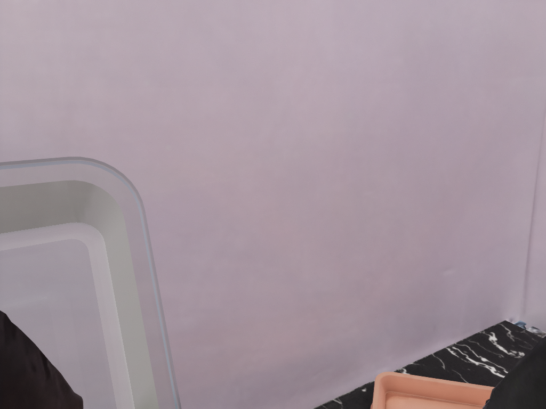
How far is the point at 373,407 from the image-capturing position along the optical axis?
16.53 inches

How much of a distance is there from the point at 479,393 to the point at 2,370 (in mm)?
489

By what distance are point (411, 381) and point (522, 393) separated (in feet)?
1.416

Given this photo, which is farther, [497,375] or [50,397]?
[497,375]

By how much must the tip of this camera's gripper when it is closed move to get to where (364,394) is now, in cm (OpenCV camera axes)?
(10.8, 18.4, 40.2)

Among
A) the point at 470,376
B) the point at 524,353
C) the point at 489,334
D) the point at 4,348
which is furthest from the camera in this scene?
the point at 489,334

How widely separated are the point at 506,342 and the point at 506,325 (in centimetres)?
4.7

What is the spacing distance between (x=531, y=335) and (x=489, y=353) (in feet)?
0.287

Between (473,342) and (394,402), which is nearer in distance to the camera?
(394,402)

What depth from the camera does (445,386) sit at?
0.451 meters

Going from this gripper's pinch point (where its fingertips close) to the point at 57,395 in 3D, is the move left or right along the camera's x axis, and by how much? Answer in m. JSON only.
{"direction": "left", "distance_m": 0.042}

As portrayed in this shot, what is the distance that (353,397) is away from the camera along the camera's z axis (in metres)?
0.489

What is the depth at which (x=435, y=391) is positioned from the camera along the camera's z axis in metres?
0.453

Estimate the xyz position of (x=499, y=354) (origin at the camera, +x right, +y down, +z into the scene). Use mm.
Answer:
(298, 198, 551)

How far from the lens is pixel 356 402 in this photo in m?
0.481

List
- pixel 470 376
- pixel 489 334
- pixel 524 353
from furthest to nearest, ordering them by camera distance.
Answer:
pixel 489 334
pixel 524 353
pixel 470 376

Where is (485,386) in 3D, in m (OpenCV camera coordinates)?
(0.225, 0.193, 0.443)

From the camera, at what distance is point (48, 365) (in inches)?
3.10

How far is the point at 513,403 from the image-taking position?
0.077m

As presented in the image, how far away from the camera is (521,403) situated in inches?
2.94

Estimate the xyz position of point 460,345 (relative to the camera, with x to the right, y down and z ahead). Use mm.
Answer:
(257, 194, 574)

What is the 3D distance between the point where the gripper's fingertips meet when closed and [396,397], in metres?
0.427

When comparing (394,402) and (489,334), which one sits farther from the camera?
(489,334)

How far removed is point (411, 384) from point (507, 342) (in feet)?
0.681

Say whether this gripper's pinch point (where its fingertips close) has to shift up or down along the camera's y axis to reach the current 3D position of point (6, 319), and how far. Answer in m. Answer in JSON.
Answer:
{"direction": "up", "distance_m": 0.021}

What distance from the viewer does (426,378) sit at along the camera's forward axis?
459 mm
